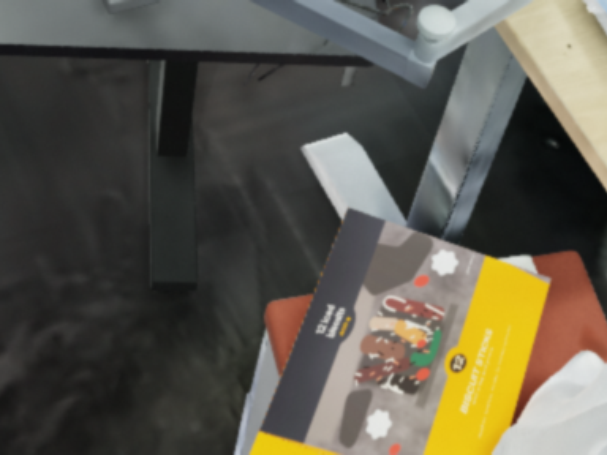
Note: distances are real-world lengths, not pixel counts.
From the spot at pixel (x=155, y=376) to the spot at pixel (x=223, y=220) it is 0.31 m.
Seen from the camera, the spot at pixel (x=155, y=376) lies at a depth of 2.18 m.
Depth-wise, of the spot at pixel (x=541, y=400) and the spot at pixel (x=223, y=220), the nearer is the spot at pixel (x=541, y=400).
